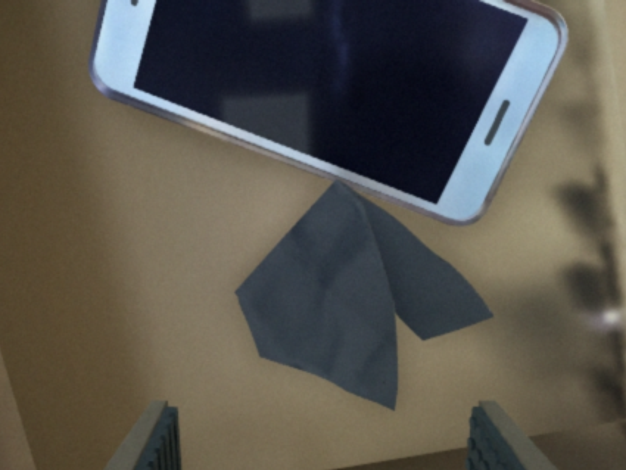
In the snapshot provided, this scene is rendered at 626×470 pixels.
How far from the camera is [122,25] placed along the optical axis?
0.158 meters

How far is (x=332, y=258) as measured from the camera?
17.6cm

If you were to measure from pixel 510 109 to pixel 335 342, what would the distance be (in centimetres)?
11.3

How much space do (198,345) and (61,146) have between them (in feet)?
0.352

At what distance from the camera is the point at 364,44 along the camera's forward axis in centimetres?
15.6

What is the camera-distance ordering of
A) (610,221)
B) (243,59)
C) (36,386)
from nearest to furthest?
(243,59) < (610,221) < (36,386)

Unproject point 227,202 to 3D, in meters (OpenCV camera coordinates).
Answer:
(-0.037, -0.014, 0.187)

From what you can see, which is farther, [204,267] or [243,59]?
[204,267]

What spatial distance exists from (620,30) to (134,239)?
0.209m

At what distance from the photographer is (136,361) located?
7.93 inches

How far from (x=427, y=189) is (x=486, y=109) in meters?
0.035

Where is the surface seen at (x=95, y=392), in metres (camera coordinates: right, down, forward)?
(-0.105, 0.076, 0.205)

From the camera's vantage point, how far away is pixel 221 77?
16.1 cm

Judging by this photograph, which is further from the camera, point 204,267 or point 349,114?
point 204,267

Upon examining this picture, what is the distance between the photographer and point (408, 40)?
0.510 ft

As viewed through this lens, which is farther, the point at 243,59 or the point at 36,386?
the point at 36,386

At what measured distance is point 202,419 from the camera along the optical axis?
20.4cm

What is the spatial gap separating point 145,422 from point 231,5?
0.451 ft

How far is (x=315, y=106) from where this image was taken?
6.39 inches

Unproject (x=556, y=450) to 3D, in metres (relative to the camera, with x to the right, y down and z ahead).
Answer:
(0.103, 0.091, 0.188)

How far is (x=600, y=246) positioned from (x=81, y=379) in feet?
0.780

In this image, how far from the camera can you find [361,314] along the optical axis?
18.3 cm

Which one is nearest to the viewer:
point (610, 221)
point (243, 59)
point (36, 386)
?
point (243, 59)
